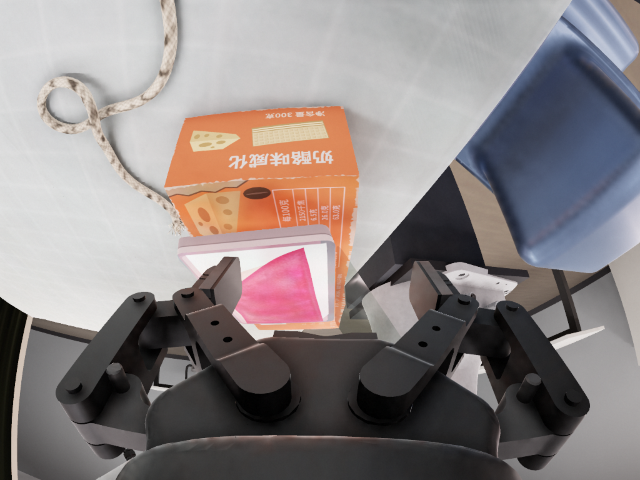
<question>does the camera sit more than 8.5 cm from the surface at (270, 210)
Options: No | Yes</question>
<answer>Yes</answer>
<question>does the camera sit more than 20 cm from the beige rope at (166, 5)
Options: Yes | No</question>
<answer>No</answer>
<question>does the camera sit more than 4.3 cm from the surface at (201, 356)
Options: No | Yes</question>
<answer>Yes</answer>
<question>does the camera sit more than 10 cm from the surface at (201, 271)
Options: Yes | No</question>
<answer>Yes</answer>
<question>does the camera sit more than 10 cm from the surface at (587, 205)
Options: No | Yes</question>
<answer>Yes</answer>
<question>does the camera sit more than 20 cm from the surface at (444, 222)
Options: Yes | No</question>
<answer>Yes</answer>
